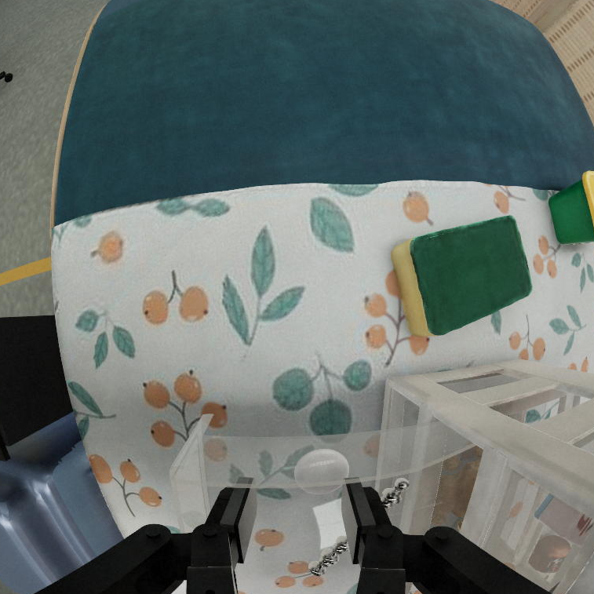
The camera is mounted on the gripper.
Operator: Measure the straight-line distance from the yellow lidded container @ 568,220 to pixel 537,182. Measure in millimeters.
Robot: 56 mm
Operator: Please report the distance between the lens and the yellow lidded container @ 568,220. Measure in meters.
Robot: 0.206 m
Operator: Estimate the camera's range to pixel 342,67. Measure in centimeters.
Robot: 21.9 cm
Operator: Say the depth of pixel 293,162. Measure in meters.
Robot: 0.213 m
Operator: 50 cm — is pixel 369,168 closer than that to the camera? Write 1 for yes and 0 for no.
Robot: 1
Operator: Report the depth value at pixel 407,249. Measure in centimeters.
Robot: 19.2 cm
